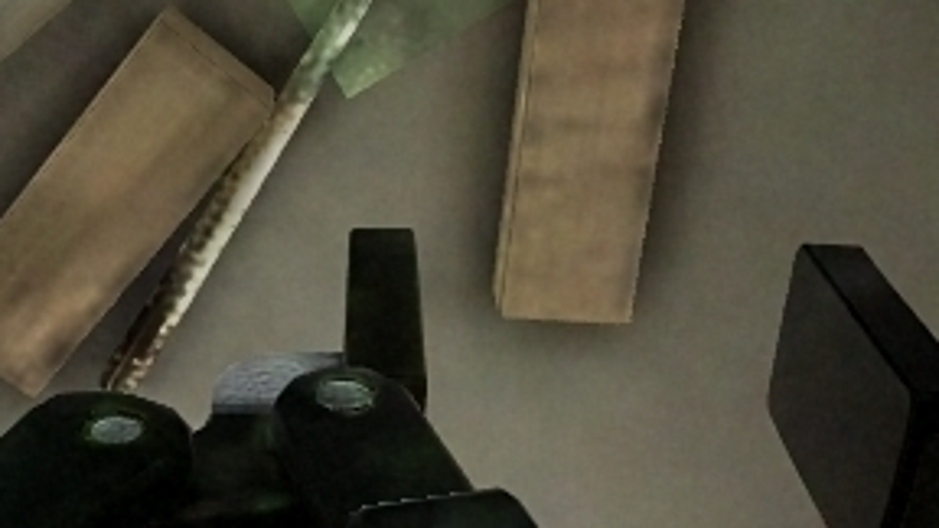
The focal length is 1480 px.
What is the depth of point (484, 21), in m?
0.27
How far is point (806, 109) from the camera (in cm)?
28.2
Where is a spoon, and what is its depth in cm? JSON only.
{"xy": [148, 330], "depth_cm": 29.7}
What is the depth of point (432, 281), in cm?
29.8
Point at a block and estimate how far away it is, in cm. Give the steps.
Location: (119, 158)
Edge pixels: (46, 162), (156, 250)
Apparent span = sqrt((156 - 46)^2 + (250 - 162)^2) = 141 px
Real span ≈ 2.5 cm
Depth = focal length * real span / apparent span = 1480 * 2.5 / 141 = 26.2 cm
